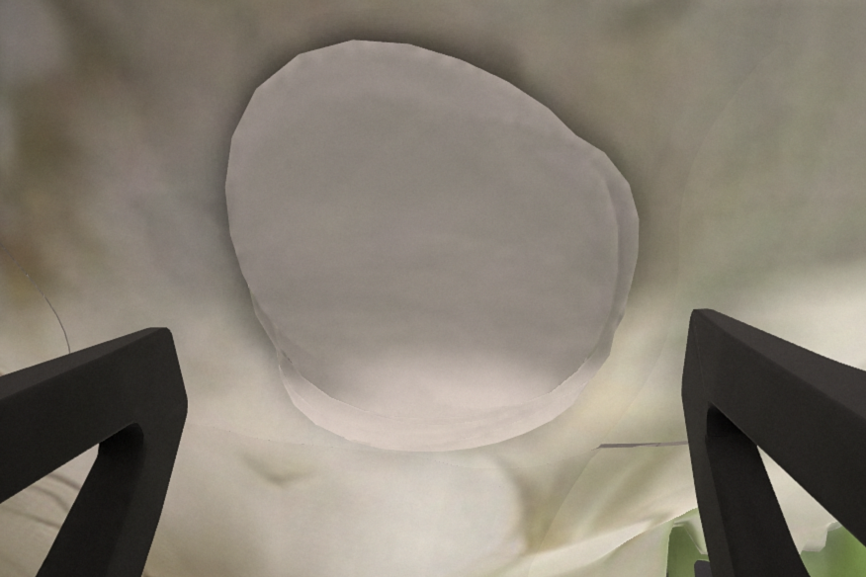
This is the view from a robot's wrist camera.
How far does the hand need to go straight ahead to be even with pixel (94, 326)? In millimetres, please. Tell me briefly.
Measured along the approach axis, the fingertips are short of pixel (94, 326) by 25 millimetres.
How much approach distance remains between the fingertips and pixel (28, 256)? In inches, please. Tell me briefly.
Only counting the approach direction, pixel (28, 256) is forward of the fingertip plane by 0.8 inches.
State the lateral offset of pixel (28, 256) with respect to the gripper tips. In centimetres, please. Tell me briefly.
The left/right displacement of pixel (28, 256) relative to the tool tip is 6.5 centimetres left.
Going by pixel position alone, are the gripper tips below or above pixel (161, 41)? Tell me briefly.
The gripper tips appear below pixel (161, 41) in the frame.
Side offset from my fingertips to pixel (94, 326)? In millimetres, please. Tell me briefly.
To line the gripper up with pixel (94, 326), it needs to move 61 millimetres left.
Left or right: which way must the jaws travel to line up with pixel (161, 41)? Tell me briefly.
For alignment with pixel (161, 41), the direction of travel is left.
